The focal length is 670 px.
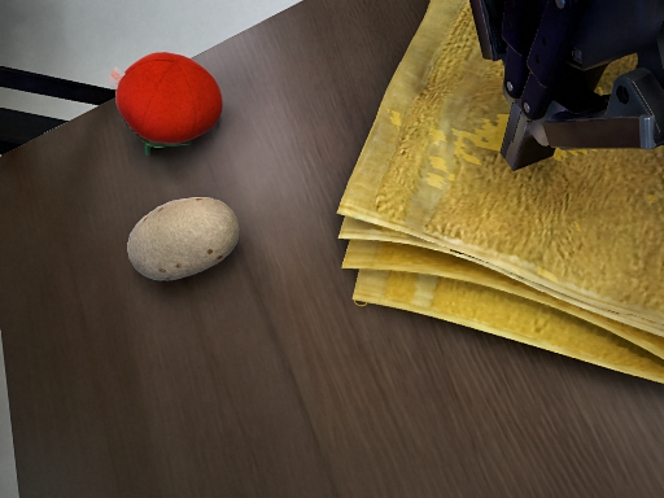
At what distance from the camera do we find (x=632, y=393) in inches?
10.77

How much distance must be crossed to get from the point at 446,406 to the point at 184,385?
130 millimetres

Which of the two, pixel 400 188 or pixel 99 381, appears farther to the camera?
pixel 99 381

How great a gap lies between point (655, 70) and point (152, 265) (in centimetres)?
23.8

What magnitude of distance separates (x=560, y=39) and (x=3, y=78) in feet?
1.036

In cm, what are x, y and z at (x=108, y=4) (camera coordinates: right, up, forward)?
(-52.6, 57.5, 158.0)

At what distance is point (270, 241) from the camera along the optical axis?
13.84 inches

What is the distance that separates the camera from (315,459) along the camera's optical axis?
301 millimetres

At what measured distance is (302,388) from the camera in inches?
12.43

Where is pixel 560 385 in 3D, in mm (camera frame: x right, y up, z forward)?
(96, -58, 283)

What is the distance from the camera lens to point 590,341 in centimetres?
27.9

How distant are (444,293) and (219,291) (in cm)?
11.7

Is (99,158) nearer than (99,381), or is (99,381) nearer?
(99,381)

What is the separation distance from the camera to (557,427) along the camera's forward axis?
27.7cm

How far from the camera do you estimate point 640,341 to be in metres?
0.267

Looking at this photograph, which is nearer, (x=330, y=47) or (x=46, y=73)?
(x=330, y=47)

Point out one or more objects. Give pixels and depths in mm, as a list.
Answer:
- red tomato (169, 109): 354 mm

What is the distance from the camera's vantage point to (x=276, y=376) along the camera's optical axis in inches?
12.66
